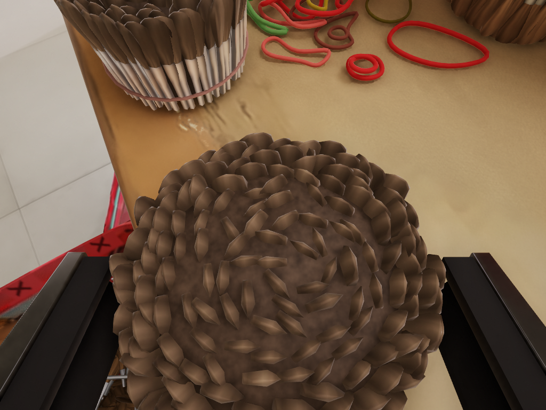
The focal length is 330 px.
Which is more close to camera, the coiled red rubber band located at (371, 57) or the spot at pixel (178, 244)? The closer one is the spot at pixel (178, 244).
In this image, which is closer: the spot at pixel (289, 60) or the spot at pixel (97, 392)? The spot at pixel (97, 392) is nearer the lens.
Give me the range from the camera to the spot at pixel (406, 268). Looks like 0.076 m.
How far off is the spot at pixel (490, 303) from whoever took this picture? The spot at pixel (490, 303) sits about 0.073 m away.
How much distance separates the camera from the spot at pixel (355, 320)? Estimated at 0.070 m.
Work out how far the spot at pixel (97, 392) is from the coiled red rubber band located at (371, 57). That's roughly 0.161 m.
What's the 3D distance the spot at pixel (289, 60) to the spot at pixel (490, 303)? I'd say 0.132 m.
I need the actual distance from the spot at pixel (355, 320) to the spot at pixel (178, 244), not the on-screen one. About 0.043 m.
